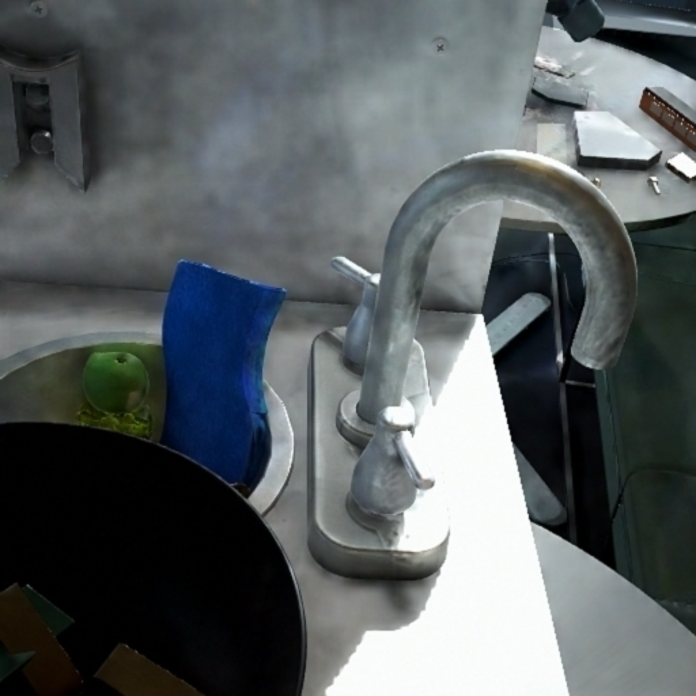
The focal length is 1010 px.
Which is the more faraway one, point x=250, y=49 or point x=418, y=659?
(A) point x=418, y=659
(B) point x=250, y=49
B
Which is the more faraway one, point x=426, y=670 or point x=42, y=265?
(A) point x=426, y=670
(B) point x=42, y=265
B
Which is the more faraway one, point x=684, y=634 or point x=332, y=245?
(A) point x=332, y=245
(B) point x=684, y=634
B
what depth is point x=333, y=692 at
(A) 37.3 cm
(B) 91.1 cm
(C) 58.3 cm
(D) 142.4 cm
A
